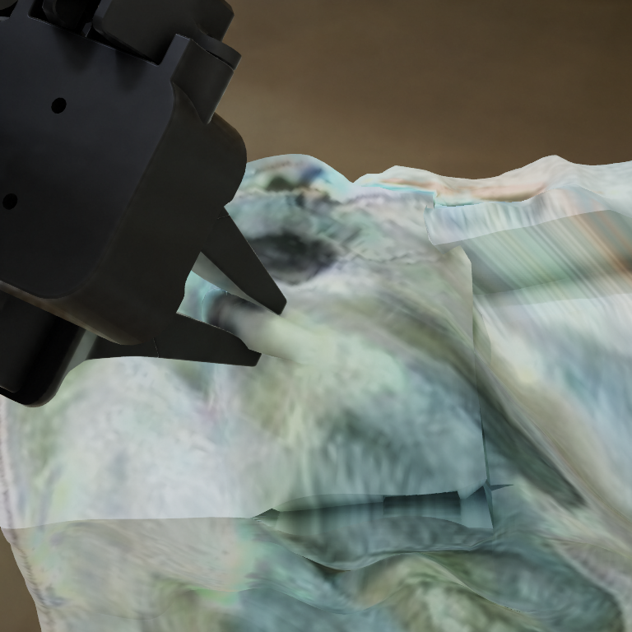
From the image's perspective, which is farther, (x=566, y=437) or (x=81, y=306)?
(x=566, y=437)

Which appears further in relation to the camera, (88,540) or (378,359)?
(88,540)

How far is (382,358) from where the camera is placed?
0.572 meters

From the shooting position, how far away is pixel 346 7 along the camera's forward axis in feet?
2.838

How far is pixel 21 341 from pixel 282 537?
113 millimetres

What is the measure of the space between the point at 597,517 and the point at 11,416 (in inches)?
5.83

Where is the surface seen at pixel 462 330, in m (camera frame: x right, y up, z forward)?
(0.035, -0.003, 0.576)

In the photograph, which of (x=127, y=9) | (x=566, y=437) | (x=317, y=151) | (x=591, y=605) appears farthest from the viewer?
(x=317, y=151)

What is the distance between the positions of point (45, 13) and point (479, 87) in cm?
43.0

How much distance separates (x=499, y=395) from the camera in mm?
574

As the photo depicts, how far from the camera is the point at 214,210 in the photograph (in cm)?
45.8

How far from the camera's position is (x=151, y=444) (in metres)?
0.607

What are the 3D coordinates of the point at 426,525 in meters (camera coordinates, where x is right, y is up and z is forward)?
(0.027, -0.051, 0.589)

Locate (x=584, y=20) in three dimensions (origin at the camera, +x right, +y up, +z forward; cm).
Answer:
(9.8, 10.7, 87.5)

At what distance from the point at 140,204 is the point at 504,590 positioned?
0.214m

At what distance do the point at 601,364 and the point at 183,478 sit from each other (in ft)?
0.384

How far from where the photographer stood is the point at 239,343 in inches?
21.98

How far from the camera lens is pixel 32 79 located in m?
0.451

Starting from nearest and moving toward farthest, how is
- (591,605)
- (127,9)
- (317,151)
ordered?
(127,9)
(591,605)
(317,151)

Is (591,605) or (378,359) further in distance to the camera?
(591,605)

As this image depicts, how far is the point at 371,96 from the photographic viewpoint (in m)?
0.858

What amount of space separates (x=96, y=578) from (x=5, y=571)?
194 millimetres

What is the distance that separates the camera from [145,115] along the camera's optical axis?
0.438 m
